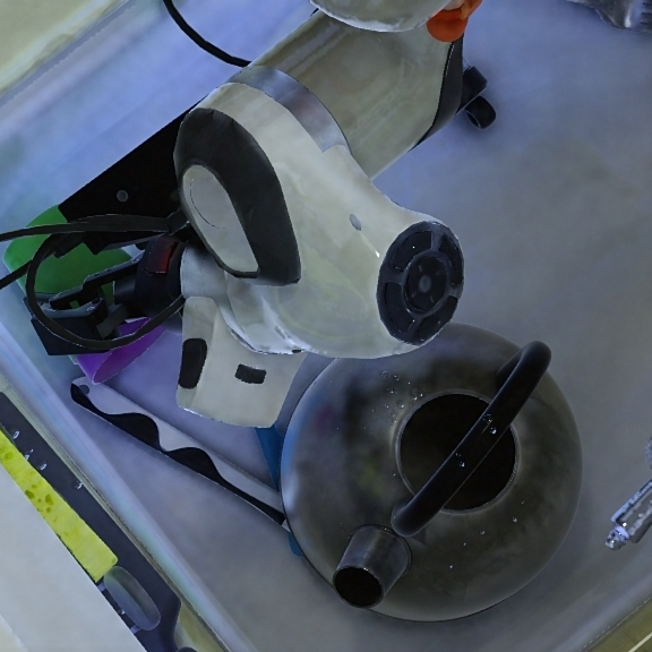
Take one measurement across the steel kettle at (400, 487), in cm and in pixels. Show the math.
Real span ≈ 19.6 cm
Endpoints: (287, 524), (578, 430)
Span in the image = √((578 - 287)² + (524 - 430)²) = 306 px
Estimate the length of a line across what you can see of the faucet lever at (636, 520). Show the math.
Real span ≈ 1.9 cm
Endpoints: (622, 506), (647, 530)
Span in the image = √((647 - 622)² + (530 - 506)²) = 35 px
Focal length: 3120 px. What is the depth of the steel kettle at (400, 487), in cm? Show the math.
Depth = focal length · real span / span in the image = 3120 · 19.6 / 306 = 199.8 cm
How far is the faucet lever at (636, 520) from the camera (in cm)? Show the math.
Depth = focal length · real span / span in the image = 3120 · 1.9 / 35 = 169.4 cm
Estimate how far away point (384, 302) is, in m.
1.710
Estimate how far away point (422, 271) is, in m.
1.723
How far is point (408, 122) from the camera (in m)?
1.758
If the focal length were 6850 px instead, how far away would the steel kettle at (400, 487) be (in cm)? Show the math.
Depth = focal length · real span / span in the image = 6850 · 19.6 / 306 = 438.8 cm
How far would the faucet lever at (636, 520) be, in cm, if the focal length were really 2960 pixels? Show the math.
Depth = focal length · real span / span in the image = 2960 · 1.9 / 35 = 160.7 cm
